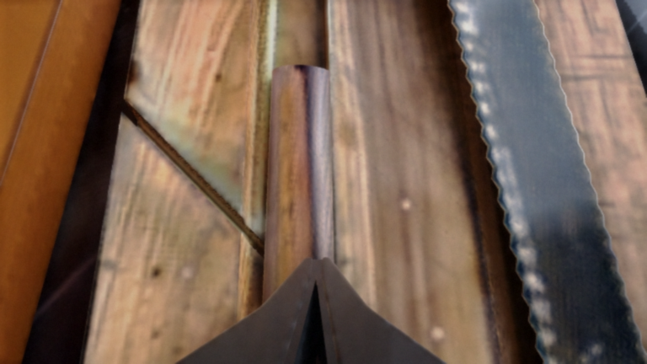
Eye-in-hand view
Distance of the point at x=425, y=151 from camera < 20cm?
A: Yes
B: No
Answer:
A
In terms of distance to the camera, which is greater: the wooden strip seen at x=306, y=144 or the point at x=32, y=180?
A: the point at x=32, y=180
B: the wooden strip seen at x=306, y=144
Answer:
A
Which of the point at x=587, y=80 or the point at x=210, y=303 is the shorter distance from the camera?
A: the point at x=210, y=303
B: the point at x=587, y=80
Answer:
A
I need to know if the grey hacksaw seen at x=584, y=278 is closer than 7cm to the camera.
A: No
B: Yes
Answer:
A
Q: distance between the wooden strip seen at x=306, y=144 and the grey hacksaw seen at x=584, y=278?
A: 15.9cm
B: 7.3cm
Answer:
B
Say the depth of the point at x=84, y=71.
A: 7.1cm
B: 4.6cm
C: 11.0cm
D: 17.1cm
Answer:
D
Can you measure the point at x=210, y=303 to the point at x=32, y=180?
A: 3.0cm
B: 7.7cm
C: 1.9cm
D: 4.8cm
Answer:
B
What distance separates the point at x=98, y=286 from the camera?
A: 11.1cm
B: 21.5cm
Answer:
A
